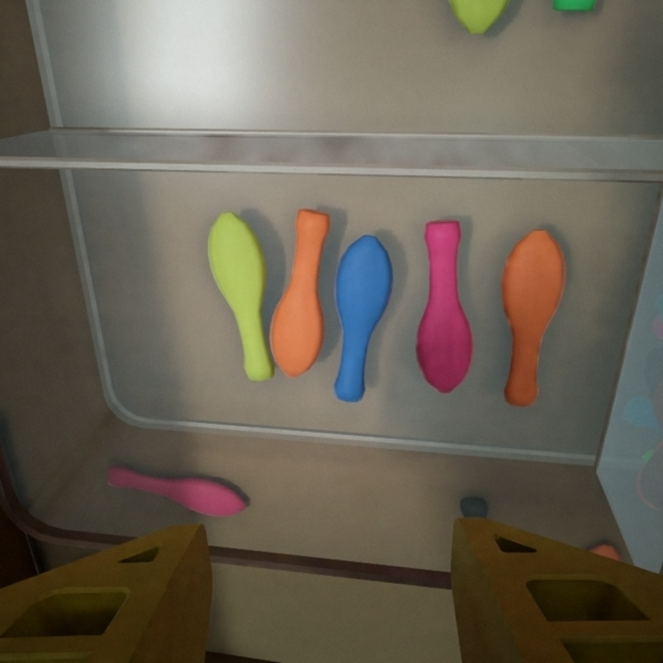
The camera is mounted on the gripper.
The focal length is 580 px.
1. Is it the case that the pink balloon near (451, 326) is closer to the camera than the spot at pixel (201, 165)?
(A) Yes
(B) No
(B)
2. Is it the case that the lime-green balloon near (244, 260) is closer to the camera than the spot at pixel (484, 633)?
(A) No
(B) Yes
(A)
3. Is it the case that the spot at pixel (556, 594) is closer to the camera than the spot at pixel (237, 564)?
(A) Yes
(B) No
(A)
